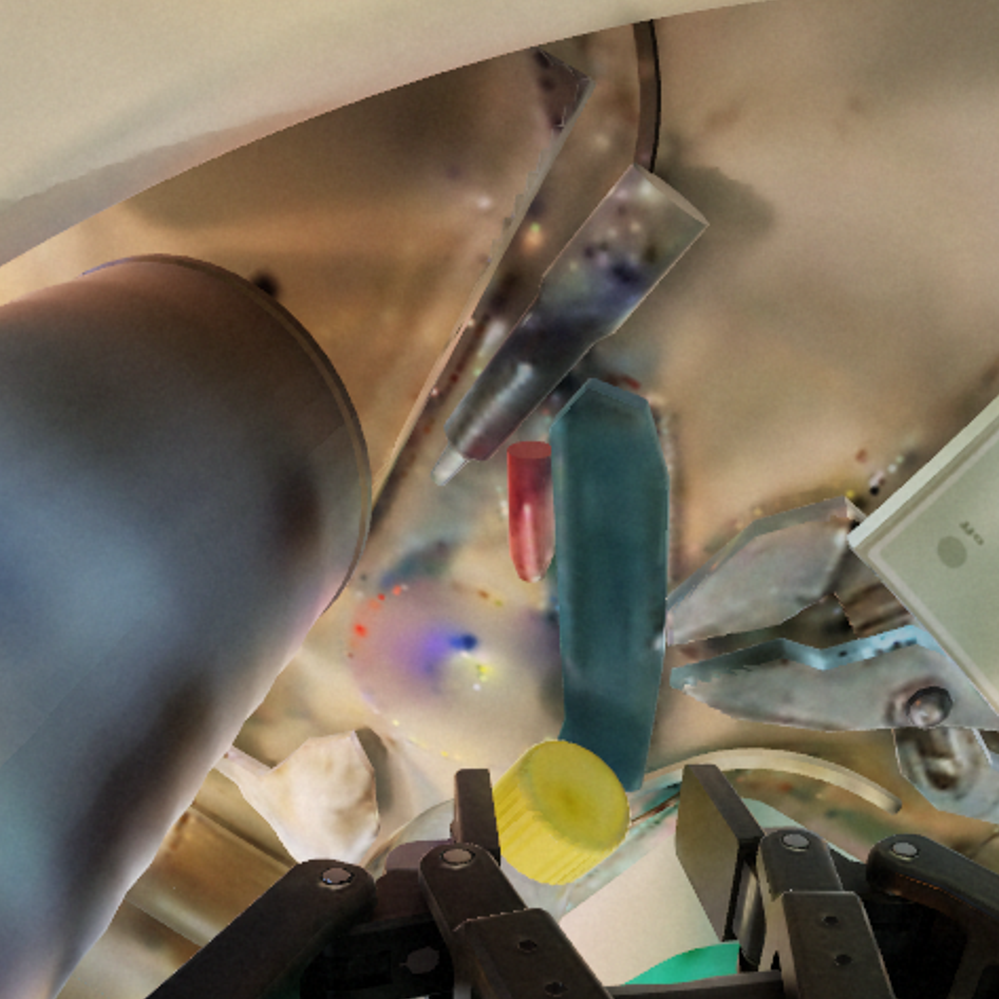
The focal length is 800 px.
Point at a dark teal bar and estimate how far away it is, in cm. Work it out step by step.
Position in the image: (628, 628)
Edges: (557, 587), (667, 584)
Span in pixels = √((667 − 557)² + (587 − 584)²) = 110 px
Actual span ≈ 2.3 cm
Distance from the camera = focal length × actual span / span in pixels = 800 × 2.3 / 110 = 16.7 cm
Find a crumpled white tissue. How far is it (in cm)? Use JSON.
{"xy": [307, 788], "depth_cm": 22.4}
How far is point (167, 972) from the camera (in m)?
0.219
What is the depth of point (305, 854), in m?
0.233
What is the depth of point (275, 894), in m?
0.105
